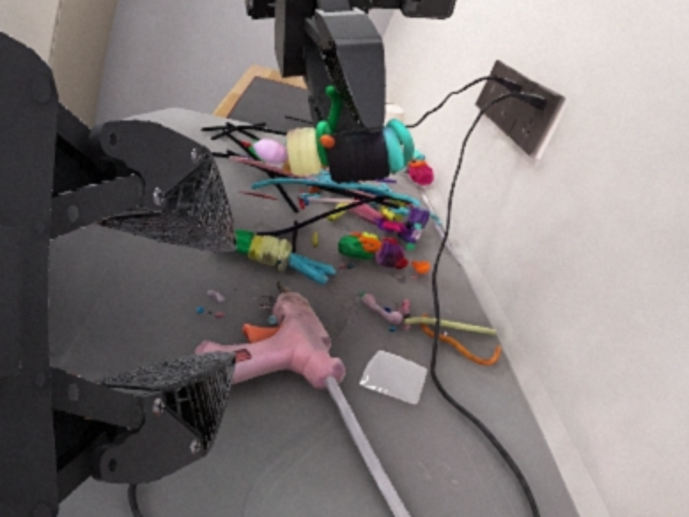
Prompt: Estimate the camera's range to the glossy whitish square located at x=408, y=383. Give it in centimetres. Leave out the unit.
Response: 40.5

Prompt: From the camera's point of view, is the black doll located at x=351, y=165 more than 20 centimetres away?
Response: yep

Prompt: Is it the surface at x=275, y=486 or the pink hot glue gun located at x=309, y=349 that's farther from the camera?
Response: pink hot glue gun located at x=309, y=349

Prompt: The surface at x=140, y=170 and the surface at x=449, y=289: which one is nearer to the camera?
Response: surface at x=140, y=170

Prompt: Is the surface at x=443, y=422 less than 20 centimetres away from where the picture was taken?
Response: nope

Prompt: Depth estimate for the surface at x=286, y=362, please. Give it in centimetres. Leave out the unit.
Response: 37.3

